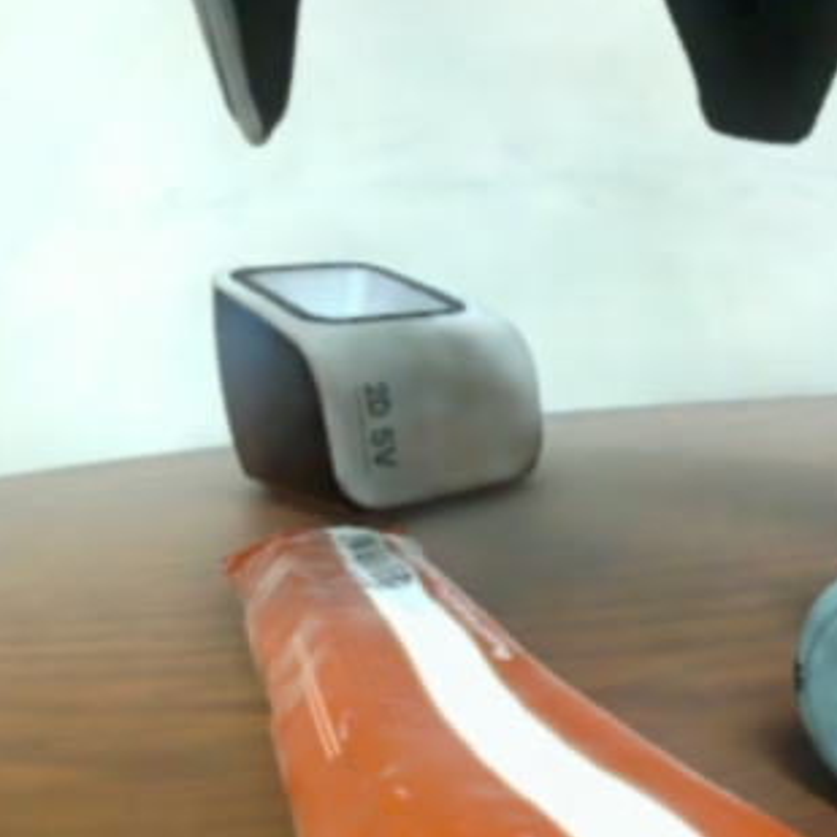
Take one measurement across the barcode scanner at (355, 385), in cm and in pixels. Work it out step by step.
True size ≈ 12.0 cm
Endpoints: (222, 395), (535, 372)
Apparent size = √((535 − 222)² + (395 − 372)²) = 314 px
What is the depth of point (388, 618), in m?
0.111
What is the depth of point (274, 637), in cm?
11.8
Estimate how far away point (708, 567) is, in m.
0.177
